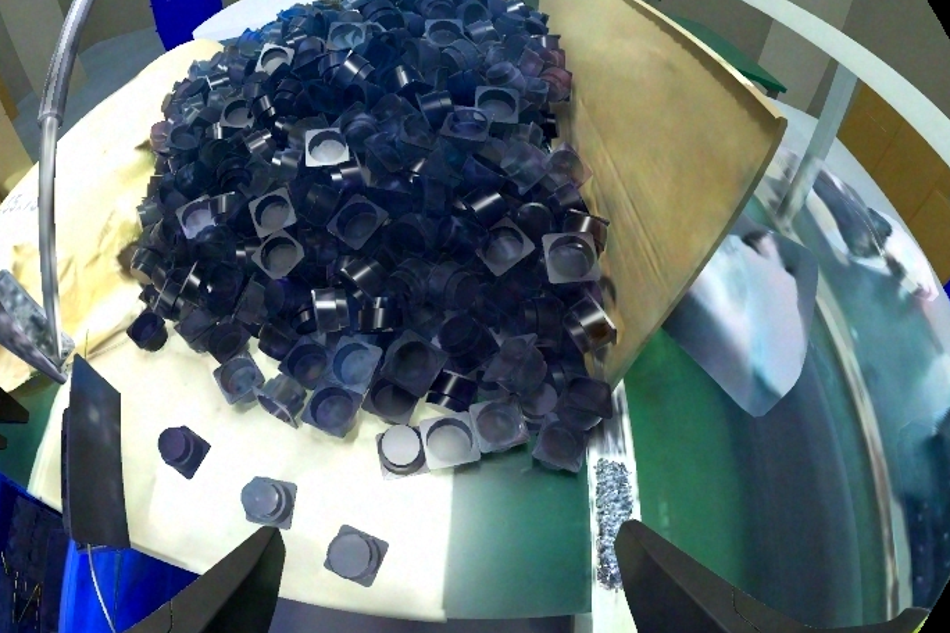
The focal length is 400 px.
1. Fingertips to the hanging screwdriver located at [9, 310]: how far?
0.199 meters
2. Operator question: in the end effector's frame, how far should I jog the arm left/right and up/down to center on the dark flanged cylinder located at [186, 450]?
left by 0.225 meters, then down by 0.126 meters
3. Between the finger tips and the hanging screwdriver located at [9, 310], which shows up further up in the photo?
the hanging screwdriver located at [9, 310]
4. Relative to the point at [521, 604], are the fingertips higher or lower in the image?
higher
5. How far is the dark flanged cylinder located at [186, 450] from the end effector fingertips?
0.320 meters
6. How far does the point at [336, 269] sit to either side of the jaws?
left by 0.092 meters
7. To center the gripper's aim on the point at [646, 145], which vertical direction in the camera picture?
up
